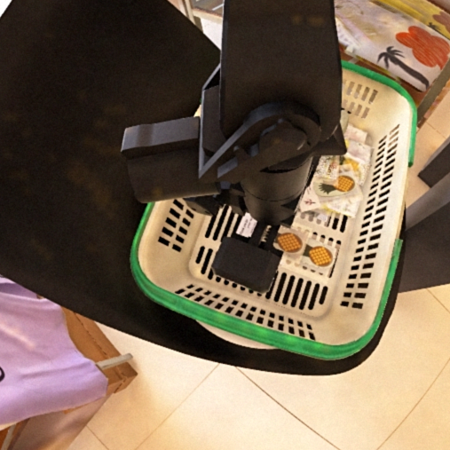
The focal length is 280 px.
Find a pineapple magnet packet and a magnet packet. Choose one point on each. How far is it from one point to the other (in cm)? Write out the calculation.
Pineapple magnet packet: pixel (317, 254), depth ≈ 40.9 cm
Magnet packet: pixel (361, 166), depth ≈ 42.0 cm
Gap in the image plane ≈ 16.8 cm
Depth gap = 42.0 − 40.9 = 1.1 cm
Total distance = √(gap in the image plane² + depth gap²) = √(16.8² + 1.1²) = 16.8 cm
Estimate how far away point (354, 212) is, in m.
0.42
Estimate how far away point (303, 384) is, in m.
0.78
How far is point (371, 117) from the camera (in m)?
0.41
